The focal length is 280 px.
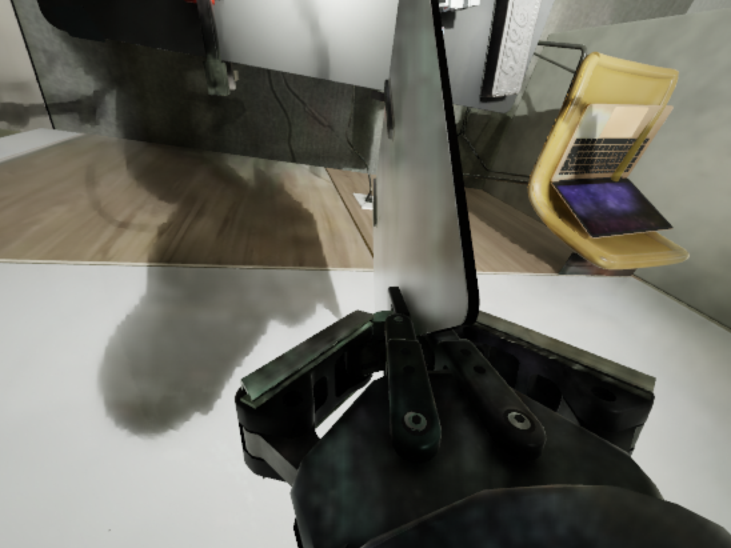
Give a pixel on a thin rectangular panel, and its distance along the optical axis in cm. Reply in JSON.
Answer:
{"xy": [442, 260], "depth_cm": 8.6}

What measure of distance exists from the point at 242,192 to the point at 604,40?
1.473 meters

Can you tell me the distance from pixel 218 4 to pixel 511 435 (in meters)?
0.448

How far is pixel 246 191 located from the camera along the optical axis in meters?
0.878

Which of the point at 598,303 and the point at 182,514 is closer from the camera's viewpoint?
the point at 182,514

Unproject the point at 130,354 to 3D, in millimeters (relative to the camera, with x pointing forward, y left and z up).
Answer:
(355, 303, -100)

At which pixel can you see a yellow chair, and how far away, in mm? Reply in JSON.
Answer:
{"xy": [606, 75], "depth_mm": 679}

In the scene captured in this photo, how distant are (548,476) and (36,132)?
5.152ft

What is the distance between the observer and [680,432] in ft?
1.483

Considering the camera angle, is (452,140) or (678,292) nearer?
(452,140)

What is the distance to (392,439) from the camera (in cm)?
7.0

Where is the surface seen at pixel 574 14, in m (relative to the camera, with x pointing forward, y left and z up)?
(1.231, -0.952, 1.199)

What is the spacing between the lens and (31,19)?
2.680ft

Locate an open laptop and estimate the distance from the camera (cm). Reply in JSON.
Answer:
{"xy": [610, 202], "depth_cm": 82.4}

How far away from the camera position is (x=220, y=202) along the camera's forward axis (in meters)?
0.775

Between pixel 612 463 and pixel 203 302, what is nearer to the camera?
pixel 612 463

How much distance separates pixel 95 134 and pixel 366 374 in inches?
59.35

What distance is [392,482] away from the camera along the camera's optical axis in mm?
64

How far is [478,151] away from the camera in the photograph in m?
1.506

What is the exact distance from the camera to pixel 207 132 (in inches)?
44.14
